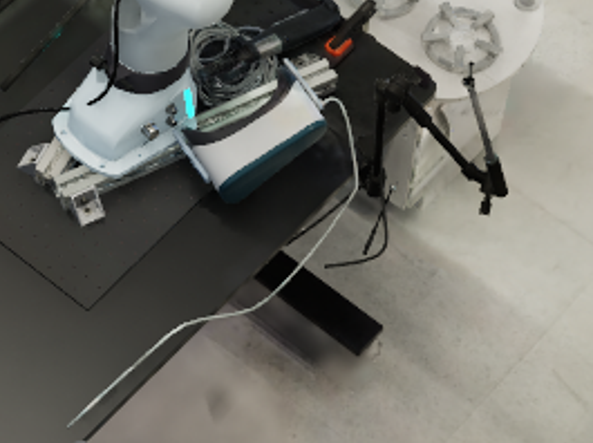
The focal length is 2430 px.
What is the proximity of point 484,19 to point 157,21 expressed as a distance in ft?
3.16

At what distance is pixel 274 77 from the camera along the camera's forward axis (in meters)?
3.67

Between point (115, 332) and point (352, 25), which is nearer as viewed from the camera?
point (115, 332)

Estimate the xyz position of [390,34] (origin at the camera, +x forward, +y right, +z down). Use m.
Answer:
(4.127, 0.159, -0.316)

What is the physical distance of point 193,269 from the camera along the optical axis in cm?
351.2

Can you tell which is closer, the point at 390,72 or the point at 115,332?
the point at 115,332

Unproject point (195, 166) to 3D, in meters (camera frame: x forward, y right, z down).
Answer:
(3.500, -0.145, -0.079)

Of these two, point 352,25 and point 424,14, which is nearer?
point 352,25

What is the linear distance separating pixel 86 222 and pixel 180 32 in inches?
13.17

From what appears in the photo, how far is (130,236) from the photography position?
352.7cm

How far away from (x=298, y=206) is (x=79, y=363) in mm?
410

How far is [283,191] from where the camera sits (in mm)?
3589

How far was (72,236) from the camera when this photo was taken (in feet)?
11.55

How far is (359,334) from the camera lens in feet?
13.87

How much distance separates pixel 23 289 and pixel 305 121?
0.47 m

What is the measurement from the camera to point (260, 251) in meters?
3.53

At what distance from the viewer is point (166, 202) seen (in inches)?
140.13

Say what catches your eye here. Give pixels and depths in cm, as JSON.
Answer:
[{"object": "grey burner grate", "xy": [453, 27], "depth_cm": 412.8}]
